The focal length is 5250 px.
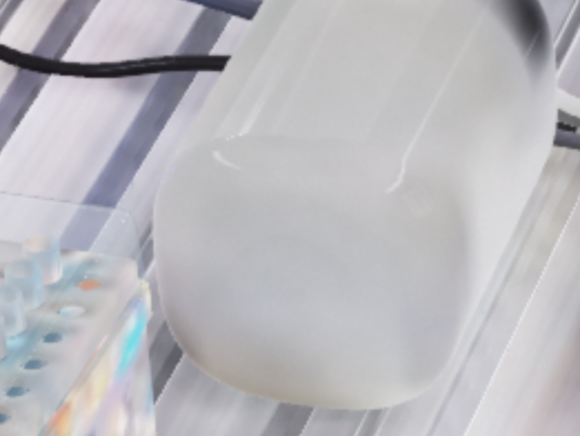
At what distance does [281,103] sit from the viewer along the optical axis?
1.278 m

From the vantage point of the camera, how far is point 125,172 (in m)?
1.424

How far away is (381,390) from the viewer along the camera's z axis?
1.287 m

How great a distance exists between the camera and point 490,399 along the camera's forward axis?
130.3 centimetres

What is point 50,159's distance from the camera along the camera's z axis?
4.639 ft

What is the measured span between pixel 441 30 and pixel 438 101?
0.093 ft

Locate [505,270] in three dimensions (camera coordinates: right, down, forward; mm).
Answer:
(55, 13, 1351)

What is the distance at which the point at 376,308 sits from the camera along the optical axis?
1273mm

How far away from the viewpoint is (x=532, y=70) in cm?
132.7

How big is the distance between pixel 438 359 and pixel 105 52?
0.214 metres

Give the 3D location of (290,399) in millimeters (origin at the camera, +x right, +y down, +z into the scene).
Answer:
(0, 45, 1299)

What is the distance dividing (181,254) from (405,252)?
5.8 centimetres

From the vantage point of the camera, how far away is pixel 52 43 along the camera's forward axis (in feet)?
4.857

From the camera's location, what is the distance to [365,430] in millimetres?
1299

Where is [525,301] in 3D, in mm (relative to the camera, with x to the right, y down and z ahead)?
(61, 22, 1356)
